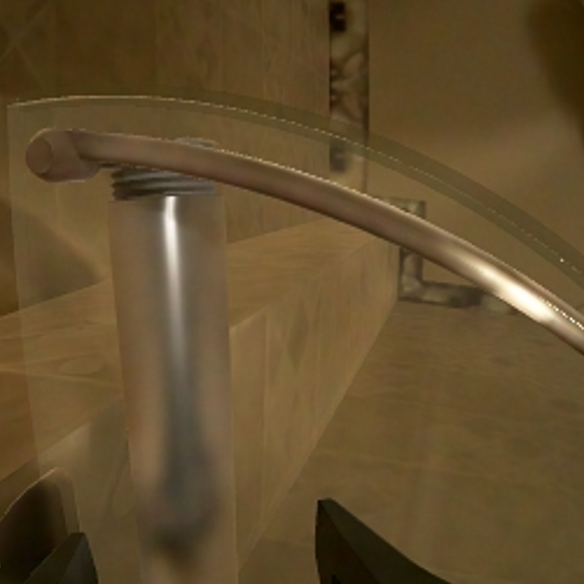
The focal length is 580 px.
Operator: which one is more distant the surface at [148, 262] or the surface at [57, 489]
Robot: surface at [57, 489]
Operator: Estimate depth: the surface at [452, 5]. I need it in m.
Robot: 1.052
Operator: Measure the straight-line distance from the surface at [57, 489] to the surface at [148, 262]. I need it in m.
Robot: 0.087
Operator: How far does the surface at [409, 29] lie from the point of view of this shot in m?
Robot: 1.085
